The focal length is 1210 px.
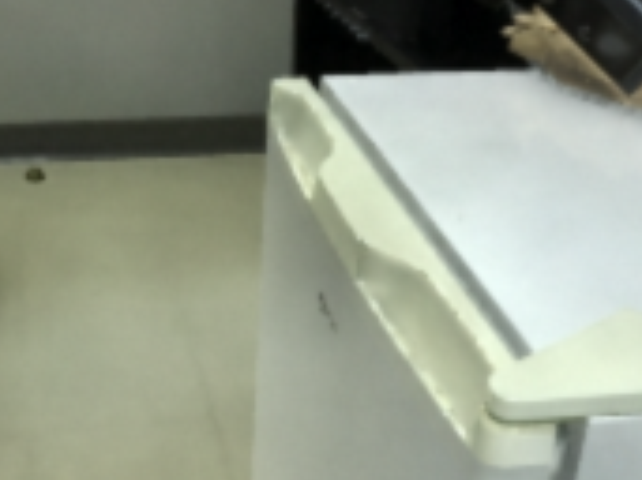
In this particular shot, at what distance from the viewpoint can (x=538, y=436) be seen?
0.52 m

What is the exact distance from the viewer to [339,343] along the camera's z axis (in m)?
0.71

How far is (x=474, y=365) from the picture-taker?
1.882 feet

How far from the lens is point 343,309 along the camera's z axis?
0.70m

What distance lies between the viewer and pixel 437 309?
621 mm
